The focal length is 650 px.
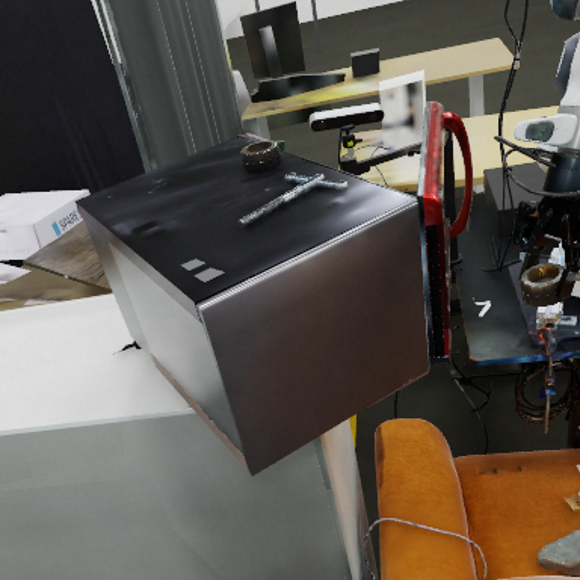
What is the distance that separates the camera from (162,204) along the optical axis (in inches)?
38.74

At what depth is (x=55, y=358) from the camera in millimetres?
1232

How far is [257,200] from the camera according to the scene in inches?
36.43

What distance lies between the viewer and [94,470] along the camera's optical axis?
1079mm

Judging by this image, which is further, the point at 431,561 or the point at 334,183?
the point at 431,561

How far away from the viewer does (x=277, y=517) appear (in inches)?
43.46

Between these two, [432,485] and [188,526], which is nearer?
[188,526]

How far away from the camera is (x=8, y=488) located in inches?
43.87

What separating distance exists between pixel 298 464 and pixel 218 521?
20.6 centimetres

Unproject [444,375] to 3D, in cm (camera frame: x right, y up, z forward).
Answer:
(63.7, -35.9, 269.8)

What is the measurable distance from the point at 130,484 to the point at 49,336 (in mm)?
399

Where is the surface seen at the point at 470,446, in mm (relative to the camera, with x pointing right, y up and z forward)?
(644, -562, 2300)

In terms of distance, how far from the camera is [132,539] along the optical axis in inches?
45.58

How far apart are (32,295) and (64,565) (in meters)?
1.074

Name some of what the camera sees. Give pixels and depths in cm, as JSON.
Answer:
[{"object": "grey t-shaped handle", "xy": [308, 182], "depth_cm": 91.8}, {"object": "brown hollow cylinder", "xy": [546, 281], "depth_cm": 90.6}]

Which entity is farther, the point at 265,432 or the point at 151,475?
the point at 151,475

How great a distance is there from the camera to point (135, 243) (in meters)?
0.880

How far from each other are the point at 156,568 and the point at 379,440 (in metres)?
0.635
